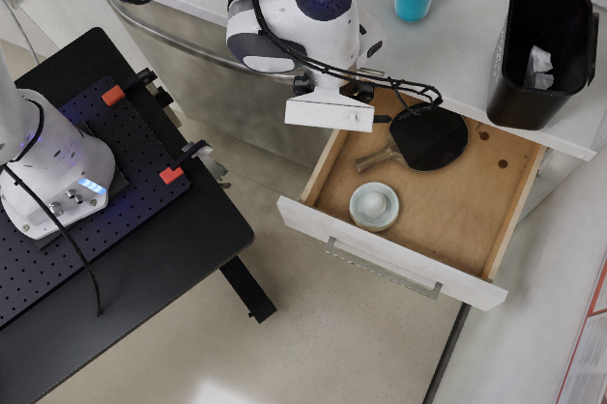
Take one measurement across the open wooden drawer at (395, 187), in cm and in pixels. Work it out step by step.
Real size ≈ 39.4 cm
Edge pixels: (318, 159), (513, 231)
Apparent size = √((513 - 318)² + (231 - 159)²) = 208 px
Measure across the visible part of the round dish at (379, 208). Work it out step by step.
Real size ≈ 10.1 cm
Edge pixels: (352, 195), (396, 217)
Apparent size = √((396 - 352)² + (217 - 195)²) = 49 px
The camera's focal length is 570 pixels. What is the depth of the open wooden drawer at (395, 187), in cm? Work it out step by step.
Depth = focal length · real size / apparent size = 570 · 39.4 / 208 = 108.0 cm
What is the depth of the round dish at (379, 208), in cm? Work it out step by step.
Depth = focal length · real size / apparent size = 570 · 10.1 / 49 = 117.5 cm
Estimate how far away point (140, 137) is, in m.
1.109
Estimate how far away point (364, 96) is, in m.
0.942
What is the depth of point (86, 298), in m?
1.055
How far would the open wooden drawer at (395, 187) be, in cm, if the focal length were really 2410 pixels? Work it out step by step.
Depth = focal length · real size / apparent size = 2410 · 39.4 / 208 = 456.5 cm
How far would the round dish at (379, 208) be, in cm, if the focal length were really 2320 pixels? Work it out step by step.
Depth = focal length · real size / apparent size = 2320 · 10.1 / 49 = 478.2 cm
